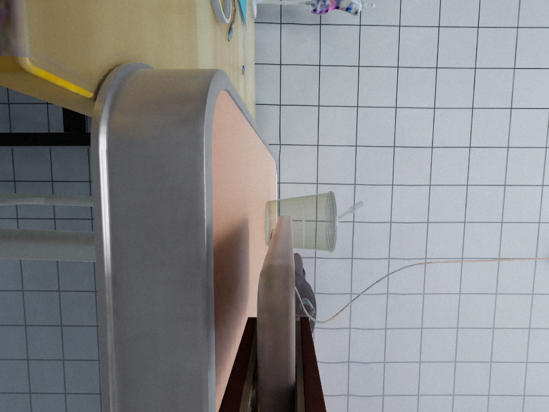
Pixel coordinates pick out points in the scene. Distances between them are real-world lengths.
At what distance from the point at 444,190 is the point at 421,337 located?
0.41 m

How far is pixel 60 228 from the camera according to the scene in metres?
0.77

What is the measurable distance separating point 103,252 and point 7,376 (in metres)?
1.07

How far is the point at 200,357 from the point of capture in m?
0.13

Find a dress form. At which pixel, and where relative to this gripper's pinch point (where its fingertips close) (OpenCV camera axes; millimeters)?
(324, 8), offset (108, -486, 478)

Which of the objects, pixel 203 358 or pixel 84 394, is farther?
pixel 84 394

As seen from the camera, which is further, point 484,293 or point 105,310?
point 484,293

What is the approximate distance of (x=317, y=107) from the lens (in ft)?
2.31

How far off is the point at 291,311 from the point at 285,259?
0.069ft

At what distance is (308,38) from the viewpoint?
691 mm

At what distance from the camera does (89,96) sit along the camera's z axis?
0.415 ft

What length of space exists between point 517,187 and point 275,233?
2.780ft

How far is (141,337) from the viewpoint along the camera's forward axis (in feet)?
0.43

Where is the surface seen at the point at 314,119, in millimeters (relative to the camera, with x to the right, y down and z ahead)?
(105, -224, 708)

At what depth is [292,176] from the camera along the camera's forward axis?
723mm

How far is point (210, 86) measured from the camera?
132mm

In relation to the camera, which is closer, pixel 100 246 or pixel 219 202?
pixel 100 246

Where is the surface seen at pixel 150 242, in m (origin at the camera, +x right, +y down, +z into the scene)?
(-0.055, 0.016, 0.127)

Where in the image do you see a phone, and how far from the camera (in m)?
[273, 367], 0.082 m
